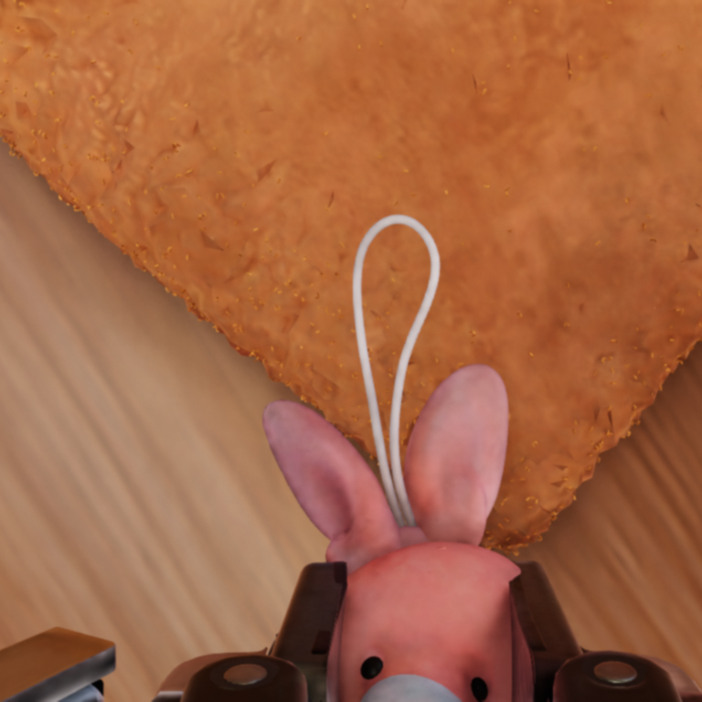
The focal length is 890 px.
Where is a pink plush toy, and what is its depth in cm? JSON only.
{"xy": [420, 632], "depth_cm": 11.3}
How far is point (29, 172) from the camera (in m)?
0.202
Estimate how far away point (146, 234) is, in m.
0.178
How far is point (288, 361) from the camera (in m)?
0.184
